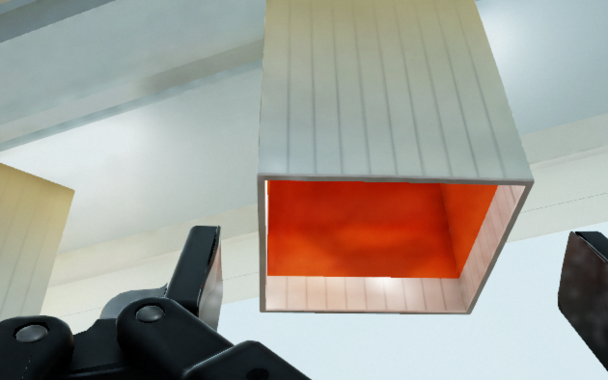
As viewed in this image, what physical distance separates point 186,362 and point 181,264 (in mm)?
37

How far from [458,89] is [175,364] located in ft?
0.412

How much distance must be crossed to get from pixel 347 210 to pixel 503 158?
0.272 ft

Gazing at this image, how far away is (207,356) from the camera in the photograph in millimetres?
97

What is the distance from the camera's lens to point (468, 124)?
177 millimetres

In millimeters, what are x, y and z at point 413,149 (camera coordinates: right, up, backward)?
(29, 11, -169)

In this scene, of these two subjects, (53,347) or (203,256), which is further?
(203,256)

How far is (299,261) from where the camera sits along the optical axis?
0.224 metres

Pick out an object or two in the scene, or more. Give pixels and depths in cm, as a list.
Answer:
- open square container [357, 215]: 24.0 cm

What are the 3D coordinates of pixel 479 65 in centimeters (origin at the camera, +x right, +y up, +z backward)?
(5.4, 3.8, -19.6)

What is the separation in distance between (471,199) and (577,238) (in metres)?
0.064

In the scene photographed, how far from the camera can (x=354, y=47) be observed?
0.198 metres

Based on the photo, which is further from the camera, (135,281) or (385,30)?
(135,281)

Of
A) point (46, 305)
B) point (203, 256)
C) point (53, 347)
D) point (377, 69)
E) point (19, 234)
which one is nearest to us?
point (53, 347)

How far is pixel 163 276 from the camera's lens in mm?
312

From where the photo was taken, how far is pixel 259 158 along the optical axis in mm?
164

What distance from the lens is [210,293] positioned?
0.136 m

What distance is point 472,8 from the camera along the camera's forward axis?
21.7cm
